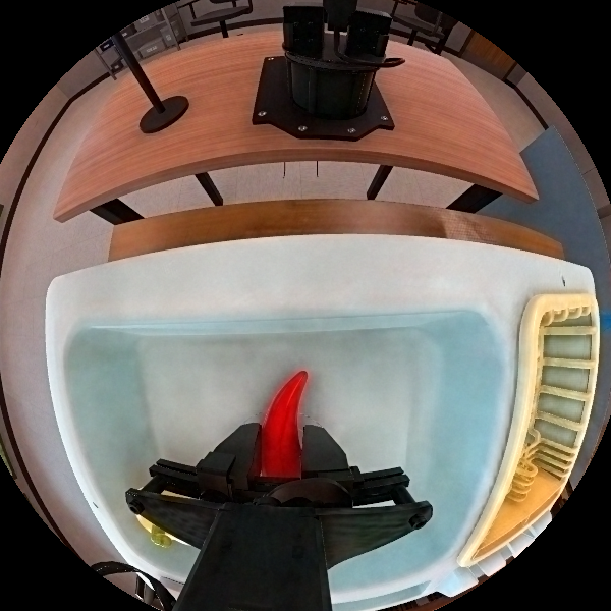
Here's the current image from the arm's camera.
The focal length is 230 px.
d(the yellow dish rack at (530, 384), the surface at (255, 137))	11.1 inches.
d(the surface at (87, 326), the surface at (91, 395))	1.7 inches.
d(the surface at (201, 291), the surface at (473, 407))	5.2 inches.
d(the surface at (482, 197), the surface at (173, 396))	20.1 inches.
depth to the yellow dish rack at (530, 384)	2.3 inches.
